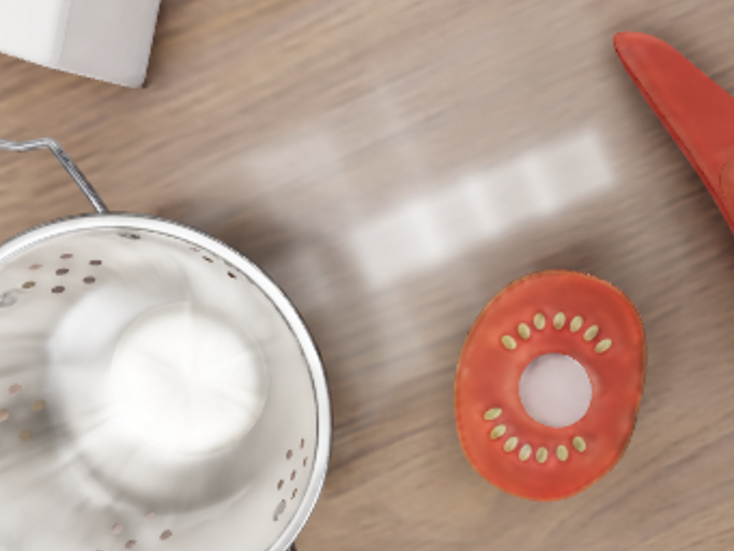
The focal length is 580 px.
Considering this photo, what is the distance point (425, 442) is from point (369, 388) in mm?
24

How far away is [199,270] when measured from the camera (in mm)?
176

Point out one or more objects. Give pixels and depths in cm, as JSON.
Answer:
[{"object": "silver colander", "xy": [196, 397], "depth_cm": 19.1}, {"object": "white salt shaker", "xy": [37, 7], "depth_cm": 15.0}]

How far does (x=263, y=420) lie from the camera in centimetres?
18.5

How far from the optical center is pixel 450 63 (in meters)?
0.162

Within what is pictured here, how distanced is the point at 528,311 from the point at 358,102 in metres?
0.079

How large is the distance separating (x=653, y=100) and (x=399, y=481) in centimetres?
13.6

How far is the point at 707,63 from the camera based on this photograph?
142 mm

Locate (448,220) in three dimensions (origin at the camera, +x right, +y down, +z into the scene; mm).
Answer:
(27, -17, 169)

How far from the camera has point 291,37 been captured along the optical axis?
17.3 centimetres

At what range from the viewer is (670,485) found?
16.5 centimetres

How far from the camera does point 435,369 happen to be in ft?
0.583

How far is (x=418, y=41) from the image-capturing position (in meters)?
0.163

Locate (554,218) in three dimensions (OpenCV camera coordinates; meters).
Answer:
(0.057, -0.017, 0.161)

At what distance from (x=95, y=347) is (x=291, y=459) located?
0.065 m
